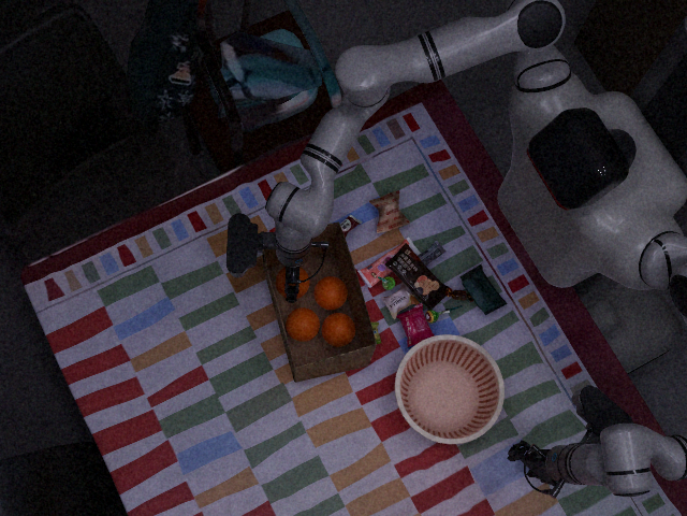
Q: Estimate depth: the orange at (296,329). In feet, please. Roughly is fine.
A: 5 feet
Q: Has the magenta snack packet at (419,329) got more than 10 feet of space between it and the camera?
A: no
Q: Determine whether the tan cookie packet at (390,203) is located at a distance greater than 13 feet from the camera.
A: no
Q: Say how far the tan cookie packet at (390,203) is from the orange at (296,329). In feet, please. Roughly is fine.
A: 1 foot
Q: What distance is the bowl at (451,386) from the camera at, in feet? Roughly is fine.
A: 6 feet
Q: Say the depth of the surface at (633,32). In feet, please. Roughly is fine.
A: 8 feet
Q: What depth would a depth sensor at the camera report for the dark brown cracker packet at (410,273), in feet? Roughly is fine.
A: 6 feet
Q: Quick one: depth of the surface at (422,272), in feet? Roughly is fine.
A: 6 feet
